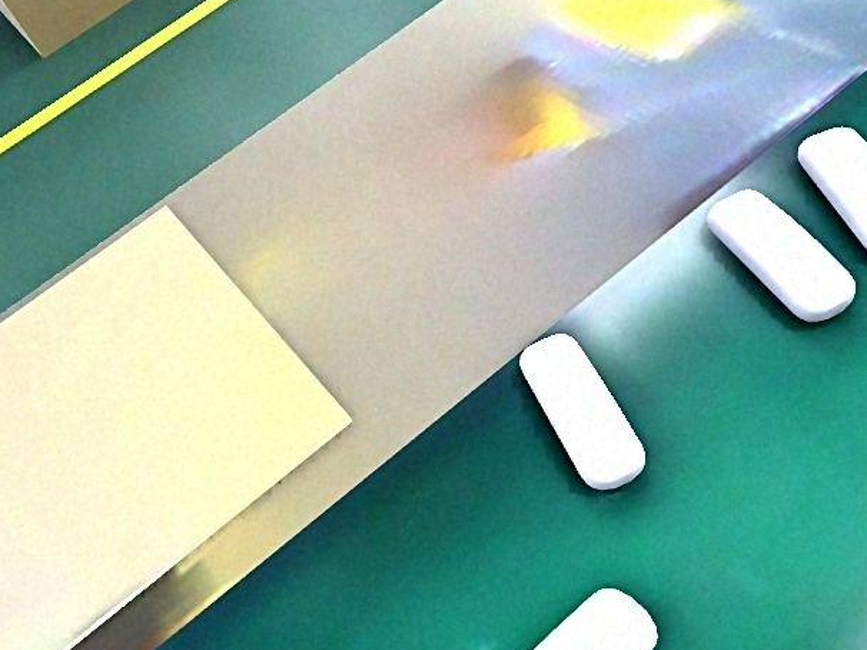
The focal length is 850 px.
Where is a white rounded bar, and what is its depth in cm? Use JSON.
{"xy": [583, 405], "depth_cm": 46.4}
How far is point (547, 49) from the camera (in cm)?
67.3
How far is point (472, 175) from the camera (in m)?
0.617
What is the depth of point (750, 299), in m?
0.499
